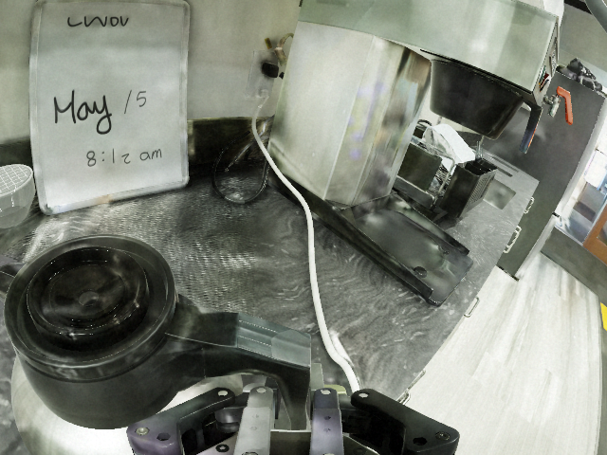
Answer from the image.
range to the black cord at 266,174 - 58.6 centimeters
viewer distance to the small whiteboard at 100,81 - 38.6 centimeters
estimated 3D distance, the small whiteboard at 100,81 to the black cord at 266,174 - 34.8 centimeters
the cutlery holder at 459,193 distance from lens - 62.7 centimeters
farther from camera (the spot at 470,213 vs the spot at 456,354) - The spot at 456,354
